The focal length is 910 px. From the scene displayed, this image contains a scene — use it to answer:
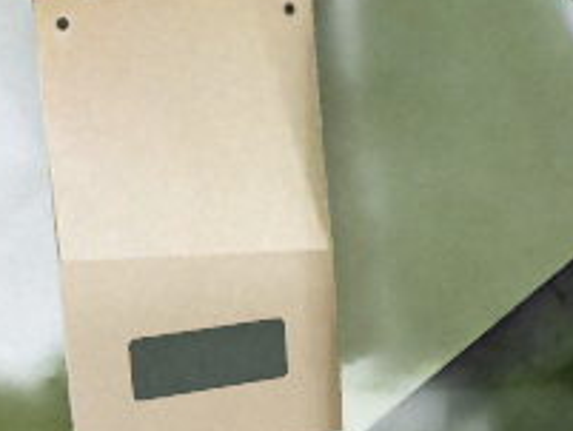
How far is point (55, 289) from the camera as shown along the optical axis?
488 mm

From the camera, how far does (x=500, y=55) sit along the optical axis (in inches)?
19.75

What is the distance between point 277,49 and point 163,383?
0.560ft

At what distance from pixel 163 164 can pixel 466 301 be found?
20.4 cm

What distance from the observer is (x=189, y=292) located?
17.11 inches

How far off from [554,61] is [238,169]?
18.8 centimetres

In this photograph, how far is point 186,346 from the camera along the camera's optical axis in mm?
435

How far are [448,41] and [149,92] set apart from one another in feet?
0.550

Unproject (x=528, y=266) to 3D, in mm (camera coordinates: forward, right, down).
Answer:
(533, 137, 30)

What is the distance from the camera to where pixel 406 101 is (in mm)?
498

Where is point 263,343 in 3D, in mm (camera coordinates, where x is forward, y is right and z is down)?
(449, -12, 64)

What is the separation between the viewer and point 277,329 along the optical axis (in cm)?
45.1

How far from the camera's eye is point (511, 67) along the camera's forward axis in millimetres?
504

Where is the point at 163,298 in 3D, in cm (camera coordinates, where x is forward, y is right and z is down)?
(43.0, -5.9, 4.0)

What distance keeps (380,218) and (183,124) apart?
136 millimetres

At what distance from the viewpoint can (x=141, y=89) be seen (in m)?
0.425

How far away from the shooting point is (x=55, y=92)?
413mm
